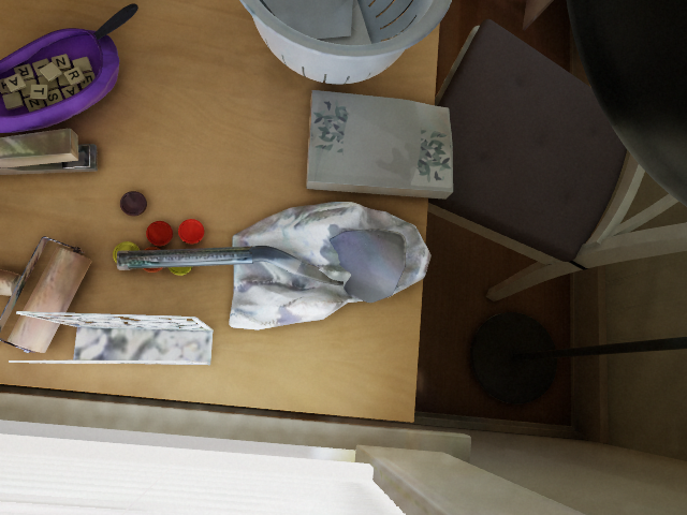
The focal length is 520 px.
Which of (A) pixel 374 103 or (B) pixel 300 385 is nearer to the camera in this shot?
(B) pixel 300 385

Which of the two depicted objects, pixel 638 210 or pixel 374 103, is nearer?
pixel 374 103

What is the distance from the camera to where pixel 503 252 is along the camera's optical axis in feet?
4.932

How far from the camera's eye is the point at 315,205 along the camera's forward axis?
65.5 cm

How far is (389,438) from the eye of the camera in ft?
2.153

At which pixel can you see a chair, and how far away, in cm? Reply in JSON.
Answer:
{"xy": [508, 171], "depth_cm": 99.9}

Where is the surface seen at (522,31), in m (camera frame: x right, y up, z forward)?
(0.581, 0.734, 1.678)

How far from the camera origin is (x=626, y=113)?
18.7 cm

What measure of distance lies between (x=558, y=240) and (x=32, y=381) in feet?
2.887

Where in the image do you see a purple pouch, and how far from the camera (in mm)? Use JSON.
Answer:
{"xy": [38, 48], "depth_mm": 621}

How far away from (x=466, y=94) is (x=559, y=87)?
204 mm

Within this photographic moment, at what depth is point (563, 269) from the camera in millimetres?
1074

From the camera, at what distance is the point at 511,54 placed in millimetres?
1058

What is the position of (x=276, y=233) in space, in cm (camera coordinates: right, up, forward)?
(-8.3, 3.0, 63.6)

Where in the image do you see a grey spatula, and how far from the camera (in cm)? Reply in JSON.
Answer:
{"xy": [374, 281], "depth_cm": 61.8}

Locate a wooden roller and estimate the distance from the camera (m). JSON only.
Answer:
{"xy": [64, 280], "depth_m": 0.571}

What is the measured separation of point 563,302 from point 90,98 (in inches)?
52.27

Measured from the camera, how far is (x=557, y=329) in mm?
1477

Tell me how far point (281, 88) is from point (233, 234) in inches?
8.42

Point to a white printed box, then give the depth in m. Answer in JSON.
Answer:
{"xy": [347, 142], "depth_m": 0.666}

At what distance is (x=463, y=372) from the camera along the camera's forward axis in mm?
1410

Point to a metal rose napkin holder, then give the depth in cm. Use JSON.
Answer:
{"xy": [134, 341], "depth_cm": 60.1}

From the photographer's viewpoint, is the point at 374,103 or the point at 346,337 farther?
the point at 374,103
